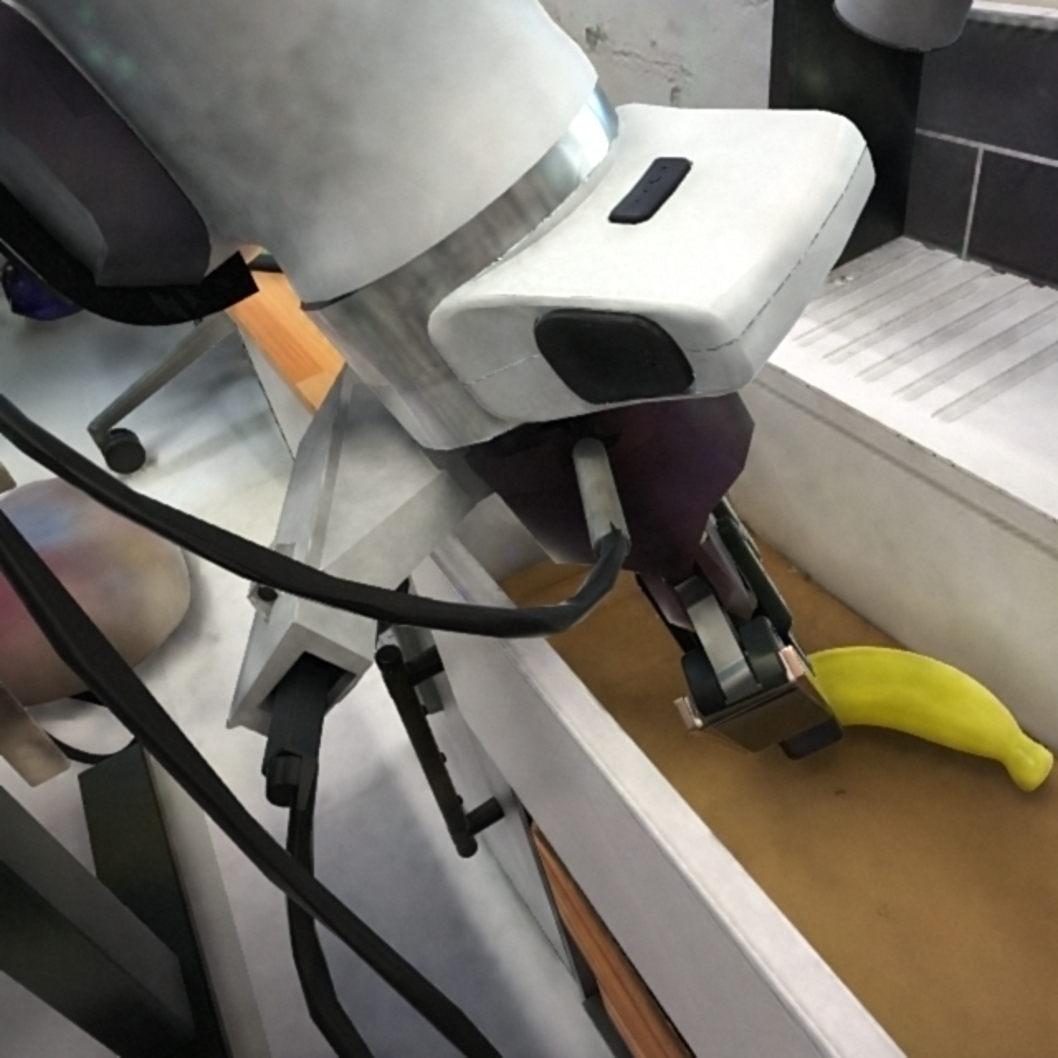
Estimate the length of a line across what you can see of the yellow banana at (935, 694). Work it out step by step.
Actual size ≈ 2.7 cm
Opposite edges: (920, 736), (946, 664)
Size in the image = √((946 - 920)² + (736 - 664)²) = 77 px
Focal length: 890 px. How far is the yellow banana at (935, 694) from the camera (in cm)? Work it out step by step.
Depth = focal length · actual size / size in the image = 890 · 2.7 / 77 = 31.2 cm
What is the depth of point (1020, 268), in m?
0.38
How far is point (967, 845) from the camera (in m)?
0.30
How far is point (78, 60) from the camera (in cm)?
18.1
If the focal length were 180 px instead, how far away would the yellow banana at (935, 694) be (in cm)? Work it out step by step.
Depth = focal length · actual size / size in the image = 180 · 2.7 / 77 = 6.3 cm
